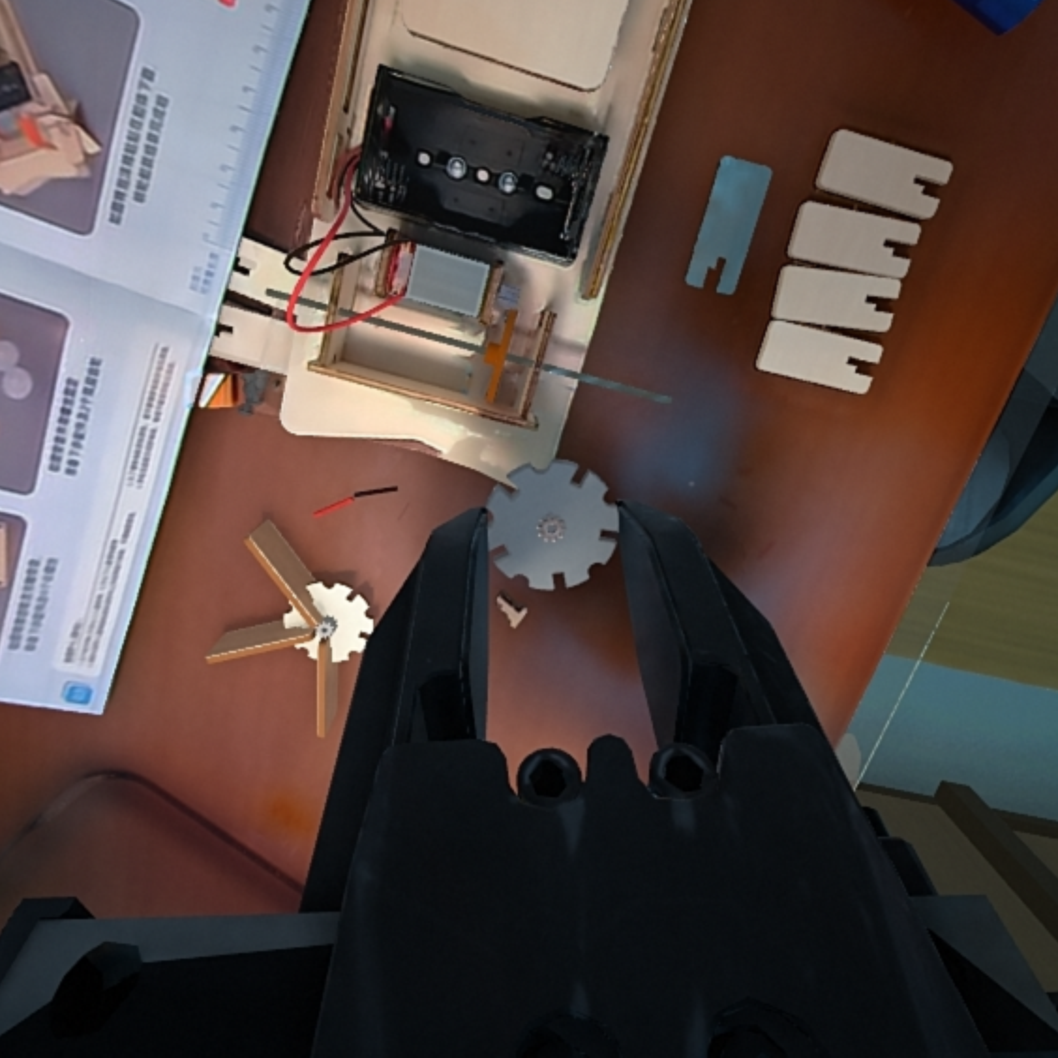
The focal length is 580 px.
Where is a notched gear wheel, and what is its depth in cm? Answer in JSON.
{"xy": [556, 518], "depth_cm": 11.9}
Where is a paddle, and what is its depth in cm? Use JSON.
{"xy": [837, 304], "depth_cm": 17.0}
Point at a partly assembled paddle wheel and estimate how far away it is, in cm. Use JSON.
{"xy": [332, 633], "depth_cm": 18.3}
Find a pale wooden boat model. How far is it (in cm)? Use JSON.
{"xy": [460, 229], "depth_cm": 15.6}
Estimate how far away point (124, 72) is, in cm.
14.2
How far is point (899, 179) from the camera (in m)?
0.162
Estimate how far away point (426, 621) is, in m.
0.079
